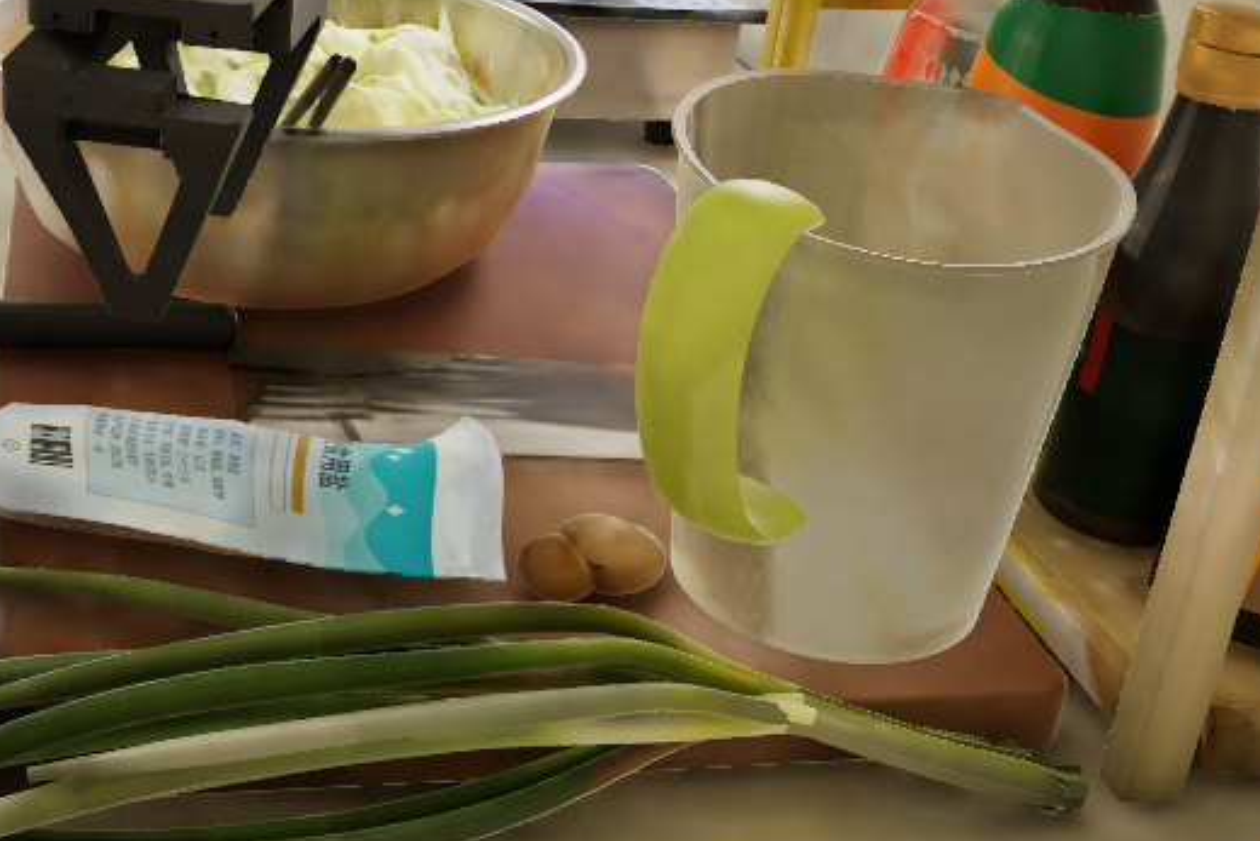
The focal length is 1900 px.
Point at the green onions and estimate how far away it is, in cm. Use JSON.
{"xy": [231, 684], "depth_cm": 52.5}
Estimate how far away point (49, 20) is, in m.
0.533
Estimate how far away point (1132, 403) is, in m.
0.693
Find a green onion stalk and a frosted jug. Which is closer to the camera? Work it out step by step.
Green onion stalk: at (195, 602), depth ≈ 58.2 cm
Frosted jug: at (866, 270), depth ≈ 52.5 cm
Comparison: 52.5 < 58.2
Closer: frosted jug
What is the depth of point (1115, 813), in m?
0.586
